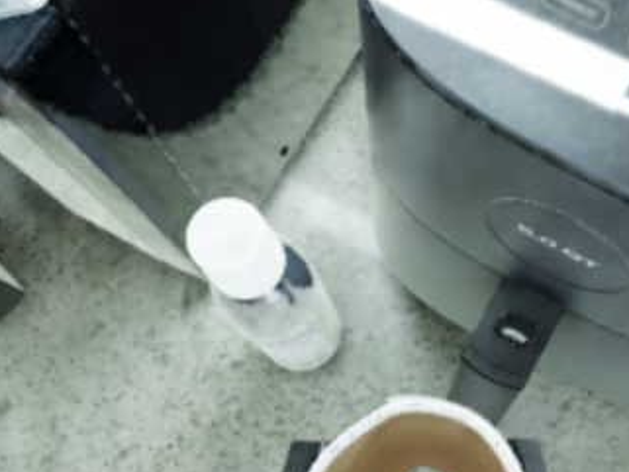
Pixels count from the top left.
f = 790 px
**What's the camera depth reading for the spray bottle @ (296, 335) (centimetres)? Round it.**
43 cm.

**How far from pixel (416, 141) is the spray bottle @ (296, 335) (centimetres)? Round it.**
15 cm.

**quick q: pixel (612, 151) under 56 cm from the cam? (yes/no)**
Yes.

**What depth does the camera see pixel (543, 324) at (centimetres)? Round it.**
36 cm.

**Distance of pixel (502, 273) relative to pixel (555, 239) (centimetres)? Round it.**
7 cm.

